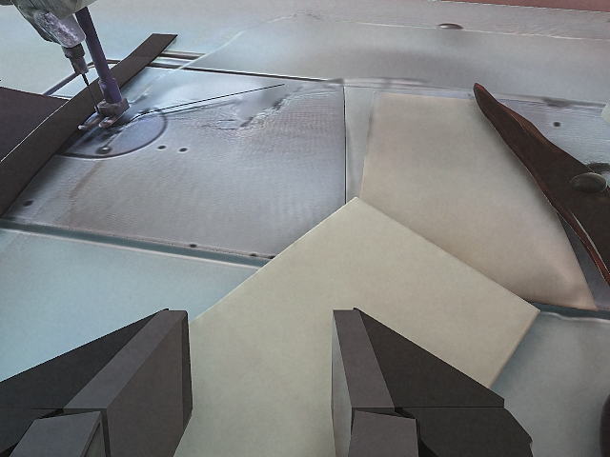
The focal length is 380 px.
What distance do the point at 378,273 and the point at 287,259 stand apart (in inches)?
1.45

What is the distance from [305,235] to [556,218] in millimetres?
116

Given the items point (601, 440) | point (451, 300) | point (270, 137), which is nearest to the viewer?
point (601, 440)

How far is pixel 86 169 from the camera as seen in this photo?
0.205 meters

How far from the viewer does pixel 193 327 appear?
0.445ft

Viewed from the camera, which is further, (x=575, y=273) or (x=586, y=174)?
(x=586, y=174)

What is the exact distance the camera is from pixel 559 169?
0.186m

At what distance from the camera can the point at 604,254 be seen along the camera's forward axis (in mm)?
149

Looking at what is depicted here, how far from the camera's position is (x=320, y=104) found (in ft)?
0.856

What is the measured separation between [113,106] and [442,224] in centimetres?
20.2

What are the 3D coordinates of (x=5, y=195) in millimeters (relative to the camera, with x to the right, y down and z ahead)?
(-143, -16, 182)

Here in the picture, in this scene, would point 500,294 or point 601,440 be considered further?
point 500,294

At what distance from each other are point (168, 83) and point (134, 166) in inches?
4.07

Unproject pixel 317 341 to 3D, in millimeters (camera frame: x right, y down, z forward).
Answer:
(4, 39, 132)

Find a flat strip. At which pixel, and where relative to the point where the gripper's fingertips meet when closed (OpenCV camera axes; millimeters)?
(32, 149), offset (-137, -75, 116)

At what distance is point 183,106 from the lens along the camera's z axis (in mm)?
257

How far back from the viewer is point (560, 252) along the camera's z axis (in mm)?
160

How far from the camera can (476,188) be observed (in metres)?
0.190
